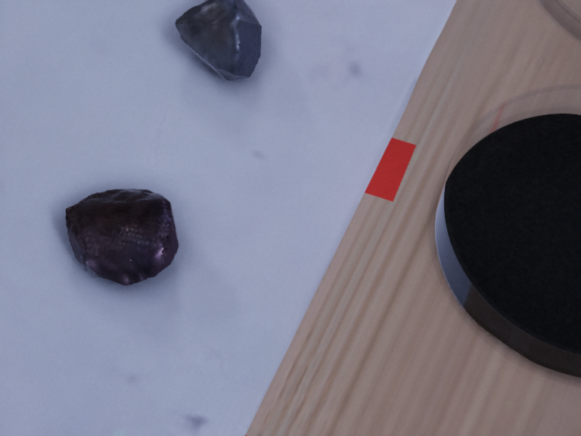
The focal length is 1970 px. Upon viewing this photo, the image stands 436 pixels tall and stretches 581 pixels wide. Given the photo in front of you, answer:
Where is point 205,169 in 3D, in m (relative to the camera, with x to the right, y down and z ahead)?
(-0.023, -0.013, 0.539)

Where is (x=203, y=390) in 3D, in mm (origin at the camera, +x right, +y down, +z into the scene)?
(-22, 44, 504)

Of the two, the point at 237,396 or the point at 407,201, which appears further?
the point at 407,201

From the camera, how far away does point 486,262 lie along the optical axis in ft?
1.74

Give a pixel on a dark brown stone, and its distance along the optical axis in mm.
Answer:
[147, 236], 506 mm

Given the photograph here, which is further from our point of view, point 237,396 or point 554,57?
point 554,57

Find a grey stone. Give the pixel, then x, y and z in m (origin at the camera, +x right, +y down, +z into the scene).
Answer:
(221,34), at (-0.019, -0.051, 0.541)

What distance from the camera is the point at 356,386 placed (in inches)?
20.08

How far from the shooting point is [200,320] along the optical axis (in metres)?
0.51

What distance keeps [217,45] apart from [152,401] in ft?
0.34

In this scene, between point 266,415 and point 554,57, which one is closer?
point 266,415

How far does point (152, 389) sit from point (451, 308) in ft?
0.28

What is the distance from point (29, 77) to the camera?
548 millimetres

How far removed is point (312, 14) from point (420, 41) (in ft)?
0.11

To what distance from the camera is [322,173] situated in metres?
0.54

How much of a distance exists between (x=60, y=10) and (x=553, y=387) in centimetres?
17.6

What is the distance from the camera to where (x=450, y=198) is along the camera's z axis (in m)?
0.54

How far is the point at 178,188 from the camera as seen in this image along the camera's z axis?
535 millimetres

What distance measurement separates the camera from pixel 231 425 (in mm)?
500
